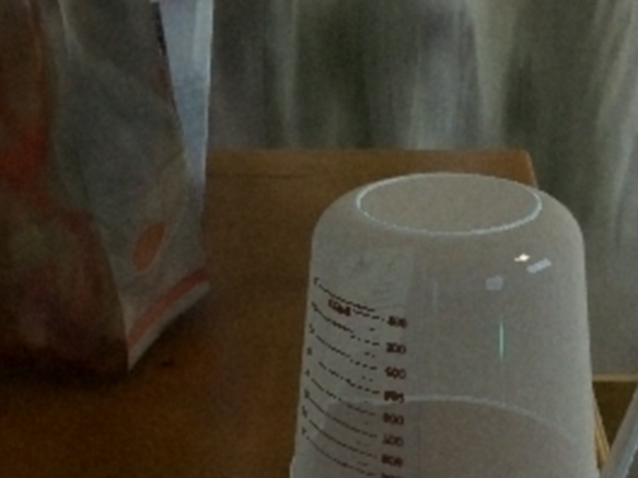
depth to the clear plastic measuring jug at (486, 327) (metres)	0.427
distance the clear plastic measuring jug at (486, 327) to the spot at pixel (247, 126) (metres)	1.074
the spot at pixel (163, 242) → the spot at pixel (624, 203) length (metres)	0.973
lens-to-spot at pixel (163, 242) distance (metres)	0.621
